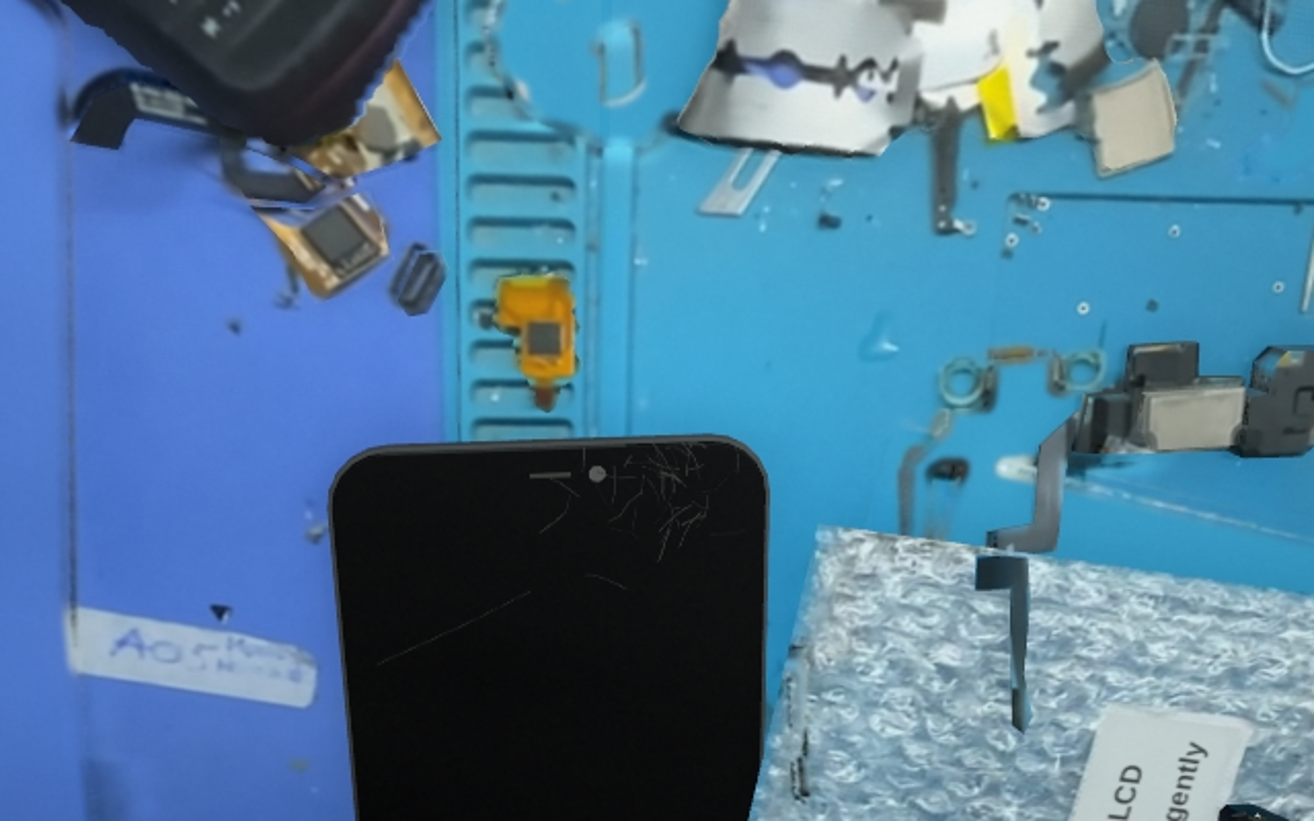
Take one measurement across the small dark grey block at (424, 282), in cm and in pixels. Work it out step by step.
Actual size ≈ 1.2 cm
Opposite edges: (408, 315), (440, 250)
Size in the image = √((440 - 408)² + (315 - 250)²) = 72 px
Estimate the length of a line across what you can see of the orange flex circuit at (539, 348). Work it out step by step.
Actual size ≈ 2.2 cm
Opposite edges: (527, 273), (550, 410)
Size in the image = √((550 - 527)² + (410 - 273)²) = 139 px
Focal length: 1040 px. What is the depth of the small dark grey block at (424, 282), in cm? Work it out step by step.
Depth = focal length × actual size / size in the image = 1040 × 1.2 / 72 = 17.3 cm
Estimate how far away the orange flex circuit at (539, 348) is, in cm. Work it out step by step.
Depth = focal length × actual size / size in the image = 1040 × 2.2 / 139 = 16.5 cm
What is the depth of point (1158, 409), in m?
0.177
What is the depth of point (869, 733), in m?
0.185
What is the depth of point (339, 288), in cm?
16.2
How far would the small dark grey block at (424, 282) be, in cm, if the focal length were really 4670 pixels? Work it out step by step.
Depth = focal length × actual size / size in the image = 4670 × 1.2 / 72 = 77.8 cm
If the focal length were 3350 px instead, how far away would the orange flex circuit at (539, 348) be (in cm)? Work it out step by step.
Depth = focal length × actual size / size in the image = 3350 × 2.2 / 139 = 53.0 cm
